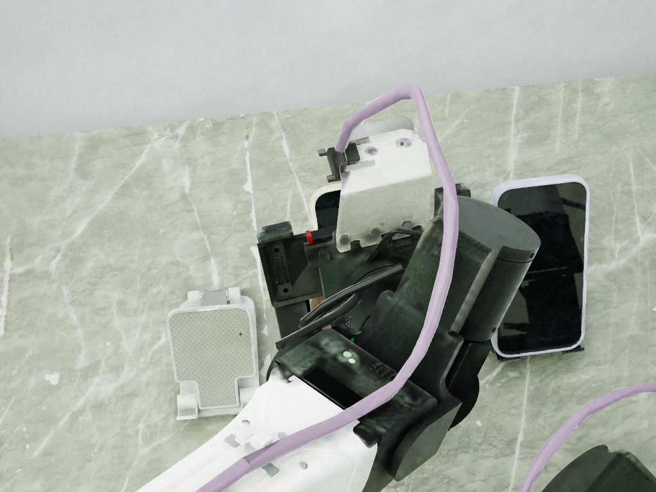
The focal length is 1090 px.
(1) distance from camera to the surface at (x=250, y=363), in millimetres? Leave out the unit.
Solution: 858
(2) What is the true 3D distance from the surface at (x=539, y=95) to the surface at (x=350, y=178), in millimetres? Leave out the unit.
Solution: 499
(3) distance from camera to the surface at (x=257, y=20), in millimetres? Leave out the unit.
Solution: 991
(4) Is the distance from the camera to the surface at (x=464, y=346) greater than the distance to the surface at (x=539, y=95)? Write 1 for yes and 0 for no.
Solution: 0
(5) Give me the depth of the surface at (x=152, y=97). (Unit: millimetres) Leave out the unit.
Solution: 1057
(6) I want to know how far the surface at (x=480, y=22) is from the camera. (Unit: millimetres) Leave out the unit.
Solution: 1028
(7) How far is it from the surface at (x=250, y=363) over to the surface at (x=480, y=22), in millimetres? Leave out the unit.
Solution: 403
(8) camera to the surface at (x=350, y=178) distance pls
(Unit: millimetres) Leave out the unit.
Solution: 636
